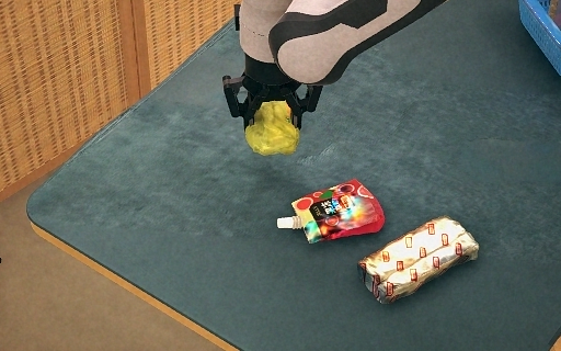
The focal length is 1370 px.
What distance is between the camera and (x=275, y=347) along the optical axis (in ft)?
5.82

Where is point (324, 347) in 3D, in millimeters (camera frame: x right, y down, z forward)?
(58, 223, 1774)

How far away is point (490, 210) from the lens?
1.93m

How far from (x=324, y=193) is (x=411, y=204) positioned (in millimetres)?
127

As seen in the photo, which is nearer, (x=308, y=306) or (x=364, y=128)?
(x=308, y=306)

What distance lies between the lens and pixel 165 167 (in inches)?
78.01

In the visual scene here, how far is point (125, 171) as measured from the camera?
6.479ft

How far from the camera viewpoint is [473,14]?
2.21m

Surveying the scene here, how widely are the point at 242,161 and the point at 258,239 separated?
148 millimetres

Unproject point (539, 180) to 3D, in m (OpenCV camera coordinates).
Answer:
(0.374, 0.007, 1.973)

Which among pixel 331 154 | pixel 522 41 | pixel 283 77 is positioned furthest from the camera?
pixel 522 41

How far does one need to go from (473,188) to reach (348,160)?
18.5 cm

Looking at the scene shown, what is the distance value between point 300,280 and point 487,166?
1.134 ft

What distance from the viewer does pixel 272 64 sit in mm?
1774

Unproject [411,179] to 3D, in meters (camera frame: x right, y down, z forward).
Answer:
(0.189, 0.006, 1.971)

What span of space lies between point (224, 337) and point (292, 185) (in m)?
0.28

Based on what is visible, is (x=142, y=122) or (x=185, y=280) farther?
(x=142, y=122)

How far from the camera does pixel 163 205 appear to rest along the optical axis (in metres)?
1.93

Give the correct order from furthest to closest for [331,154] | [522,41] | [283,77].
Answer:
[522,41] > [331,154] > [283,77]

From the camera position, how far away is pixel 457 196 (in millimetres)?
1950

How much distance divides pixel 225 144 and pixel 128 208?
183mm

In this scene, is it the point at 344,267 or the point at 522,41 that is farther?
the point at 522,41

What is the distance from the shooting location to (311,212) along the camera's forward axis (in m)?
1.89
